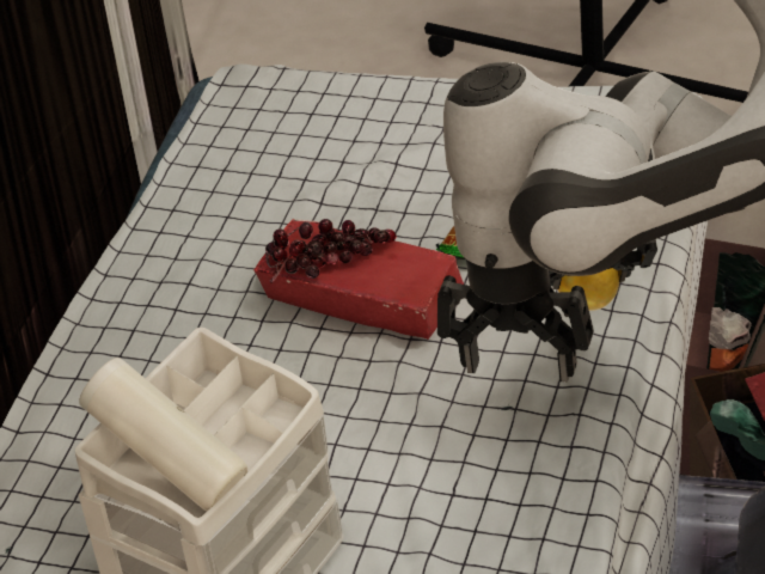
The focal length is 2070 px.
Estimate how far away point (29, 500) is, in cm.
234.7
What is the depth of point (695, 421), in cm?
309.1
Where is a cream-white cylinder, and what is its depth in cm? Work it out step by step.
Position in the image: (210, 462)
Edges: (101, 383), (229, 490)
Size in the image = sqrt((229 - 101)^2 + (490 - 383)^2) = 167 px
True size: about 16.4 cm
Depth = focal length * true size / size in the image = 2070 * 16.4 / 167 = 203.3 cm
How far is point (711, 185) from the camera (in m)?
1.68
